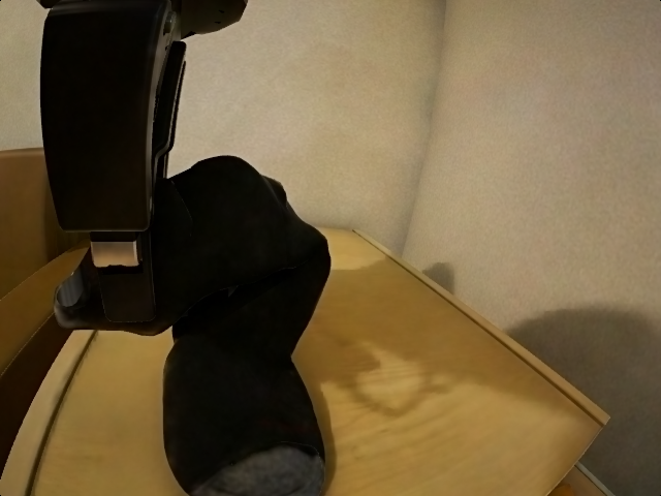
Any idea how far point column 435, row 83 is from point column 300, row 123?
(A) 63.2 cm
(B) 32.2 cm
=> B
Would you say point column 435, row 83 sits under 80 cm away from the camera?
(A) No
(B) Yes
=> B
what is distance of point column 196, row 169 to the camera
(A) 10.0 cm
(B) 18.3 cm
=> A
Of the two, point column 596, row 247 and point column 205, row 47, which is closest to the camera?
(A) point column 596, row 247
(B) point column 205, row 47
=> A
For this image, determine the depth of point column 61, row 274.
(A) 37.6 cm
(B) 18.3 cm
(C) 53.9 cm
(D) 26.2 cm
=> D
